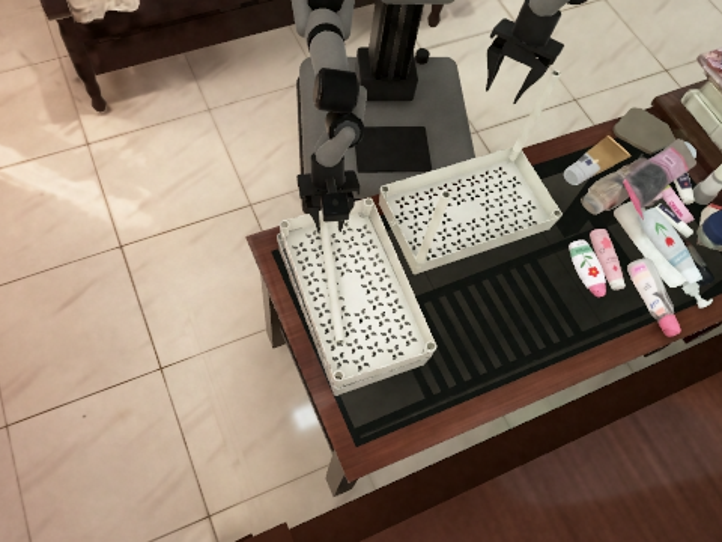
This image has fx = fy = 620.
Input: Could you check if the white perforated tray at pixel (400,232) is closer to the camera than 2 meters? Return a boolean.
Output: true
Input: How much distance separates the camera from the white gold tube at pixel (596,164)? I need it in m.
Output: ~1.37 meters
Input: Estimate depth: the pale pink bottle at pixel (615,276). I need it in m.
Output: ~1.25 meters
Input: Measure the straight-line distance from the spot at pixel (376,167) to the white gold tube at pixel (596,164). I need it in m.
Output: ~0.54 meters
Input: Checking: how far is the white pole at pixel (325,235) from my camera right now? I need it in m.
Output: ~1.18 meters
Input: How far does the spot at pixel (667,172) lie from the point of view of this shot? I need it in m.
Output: ~1.31 meters
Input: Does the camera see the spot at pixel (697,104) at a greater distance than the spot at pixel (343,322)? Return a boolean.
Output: true
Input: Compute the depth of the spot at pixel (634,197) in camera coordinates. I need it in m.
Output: ~1.26 meters
